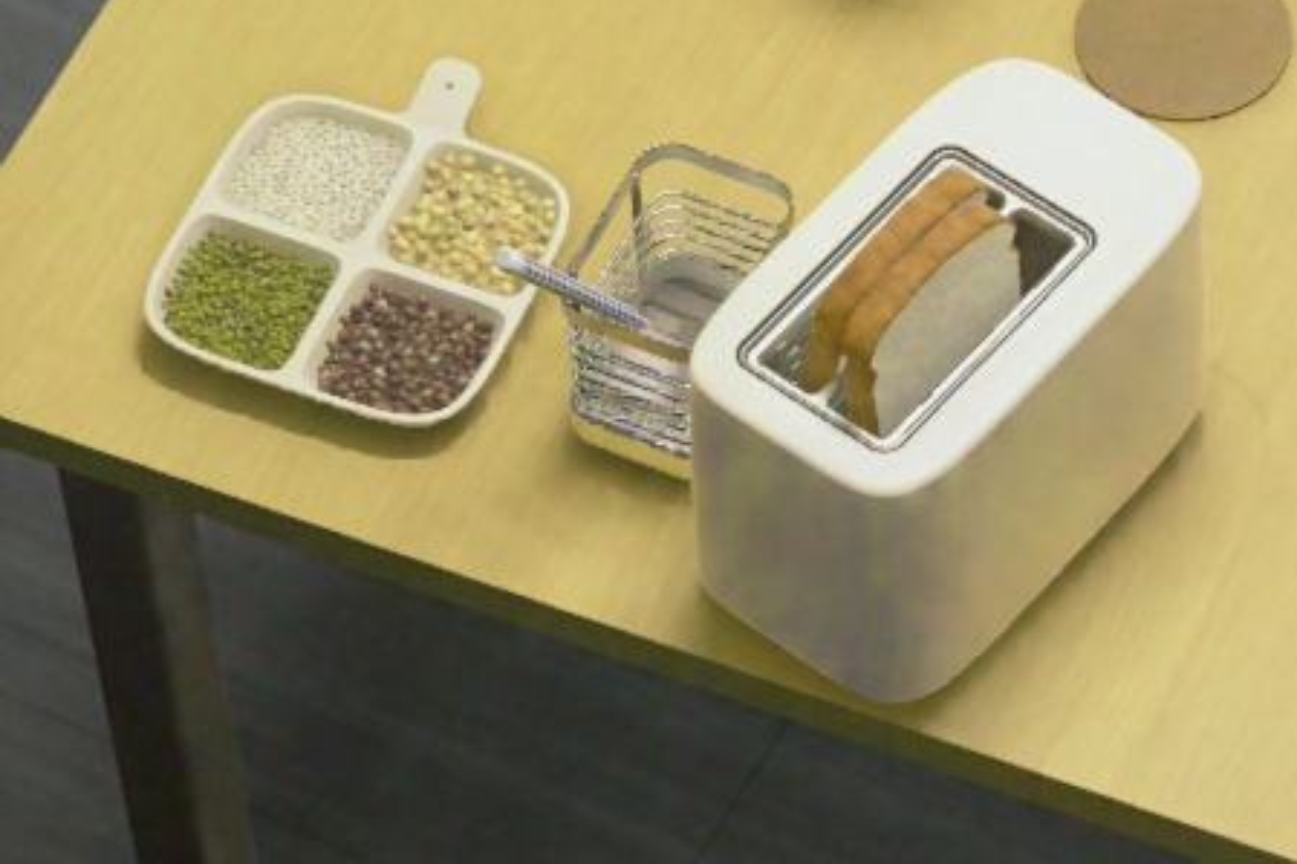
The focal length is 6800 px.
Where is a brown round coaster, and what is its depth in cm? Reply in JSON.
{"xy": [1226, 44], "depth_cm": 311.9}
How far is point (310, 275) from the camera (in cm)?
301.8
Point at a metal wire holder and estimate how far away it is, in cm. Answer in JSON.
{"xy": [688, 290], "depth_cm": 301.8}
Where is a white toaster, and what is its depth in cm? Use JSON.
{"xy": [1084, 411], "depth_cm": 285.5}
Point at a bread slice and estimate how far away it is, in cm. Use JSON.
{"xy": [948, 200], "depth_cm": 279.8}
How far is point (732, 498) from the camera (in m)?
2.835
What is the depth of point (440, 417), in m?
2.964
